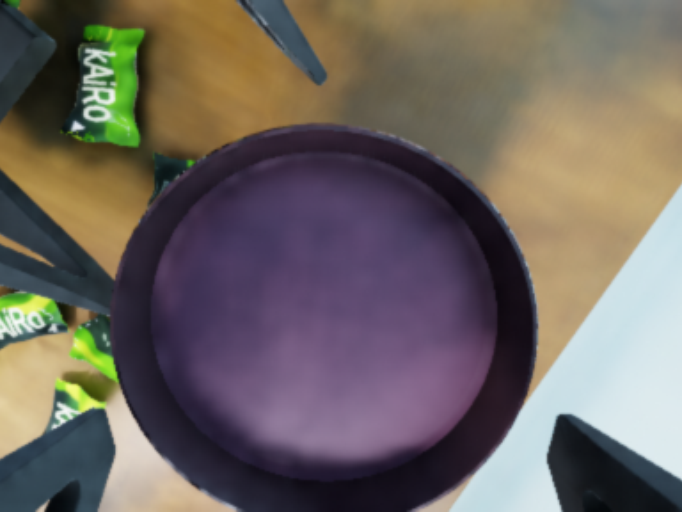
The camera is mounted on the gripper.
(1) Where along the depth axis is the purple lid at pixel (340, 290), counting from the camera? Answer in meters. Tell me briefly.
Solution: From the lens, the purple lid at pixel (340, 290) is about 0.113 m away.
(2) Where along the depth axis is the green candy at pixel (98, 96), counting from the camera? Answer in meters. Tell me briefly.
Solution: From the lens, the green candy at pixel (98, 96) is about 0.177 m away.
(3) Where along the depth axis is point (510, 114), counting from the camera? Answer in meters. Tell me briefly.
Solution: From the lens, point (510, 114) is about 0.192 m away.
